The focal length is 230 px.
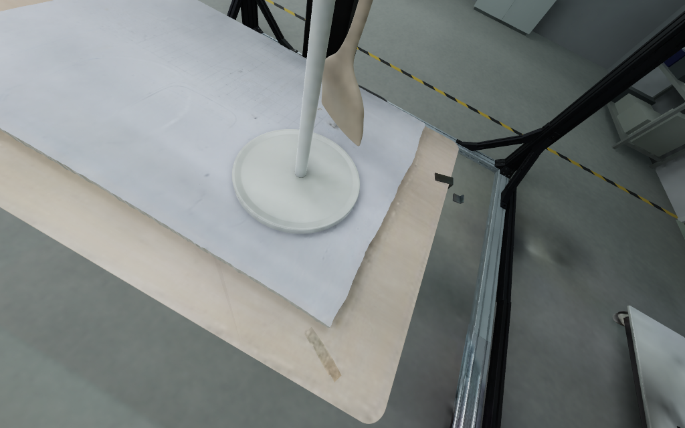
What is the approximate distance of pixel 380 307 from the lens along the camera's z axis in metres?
0.345

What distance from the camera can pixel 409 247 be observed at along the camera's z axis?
0.408 meters

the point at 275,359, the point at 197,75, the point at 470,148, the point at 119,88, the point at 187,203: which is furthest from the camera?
the point at 470,148

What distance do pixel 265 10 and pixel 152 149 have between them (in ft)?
5.720

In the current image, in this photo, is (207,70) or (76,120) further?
(207,70)

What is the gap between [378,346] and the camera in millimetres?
318

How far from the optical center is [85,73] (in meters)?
0.398

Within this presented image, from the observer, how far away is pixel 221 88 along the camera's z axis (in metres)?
0.458

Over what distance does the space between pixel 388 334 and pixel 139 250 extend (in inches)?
13.99

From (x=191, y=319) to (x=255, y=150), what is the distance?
26.3 centimetres

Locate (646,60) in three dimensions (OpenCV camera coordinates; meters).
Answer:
(1.261, -0.637, 0.962)

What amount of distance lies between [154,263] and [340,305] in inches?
9.82

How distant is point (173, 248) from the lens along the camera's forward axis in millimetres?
317

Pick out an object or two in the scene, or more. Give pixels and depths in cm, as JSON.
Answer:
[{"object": "beige spatula", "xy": [344, 115], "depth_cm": 31.0}, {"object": "white utensil stand", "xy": [279, 180], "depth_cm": 37.2}]

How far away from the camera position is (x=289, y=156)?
1.315ft

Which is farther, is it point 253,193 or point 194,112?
point 194,112

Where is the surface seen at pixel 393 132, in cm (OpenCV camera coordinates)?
(11.3, -18.2, 52.0)

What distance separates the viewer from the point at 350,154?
0.456 meters
